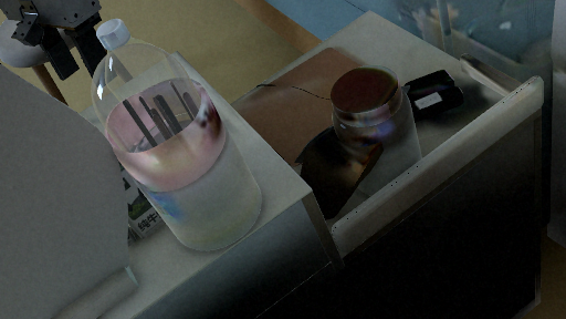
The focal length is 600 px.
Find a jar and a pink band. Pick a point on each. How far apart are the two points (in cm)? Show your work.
Jar: pixel (365, 123), depth ≈ 74.1 cm
Pink band: pixel (179, 152), depth ≈ 56.1 cm
Gap in the image plane ≈ 20.1 cm
Depth gap = 74.1 - 56.1 = 18.0 cm
Straight-line distance = √(gap in the image plane² + depth gap²) = √(20.1² + 18.0²) = 27.0 cm
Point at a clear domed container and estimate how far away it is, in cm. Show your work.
Location: (136, 81)
Edge pixels: (112, 50), (170, 137)
Apparent size = √((170 - 112)² + (137 - 50)²) = 105 px
True size ≈ 9.3 cm
Distance = focal length · true size / apparent size = 600 · 9.3 / 105 = 53.1 cm
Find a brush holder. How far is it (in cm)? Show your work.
Location: (220, 217)
Edge pixels: (165, 222), (249, 169)
Apparent size = √((249 - 165)² + (222 - 169)²) = 99 px
True size ≈ 10.7 cm
Distance = focal length · true size / apparent size = 600 · 10.7 / 99 = 64.8 cm
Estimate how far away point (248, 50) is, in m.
2.207
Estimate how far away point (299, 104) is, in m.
1.021
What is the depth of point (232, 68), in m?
2.164
